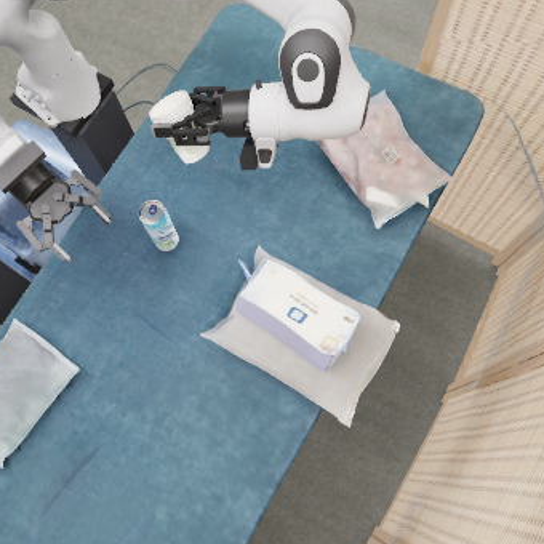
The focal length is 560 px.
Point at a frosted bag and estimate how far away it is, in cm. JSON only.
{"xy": [388, 175], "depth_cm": 116.8}
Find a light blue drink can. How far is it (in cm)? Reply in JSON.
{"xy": [167, 232], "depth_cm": 116.6}
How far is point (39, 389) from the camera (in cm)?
117.7
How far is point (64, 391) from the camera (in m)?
1.195
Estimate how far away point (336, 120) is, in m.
0.833
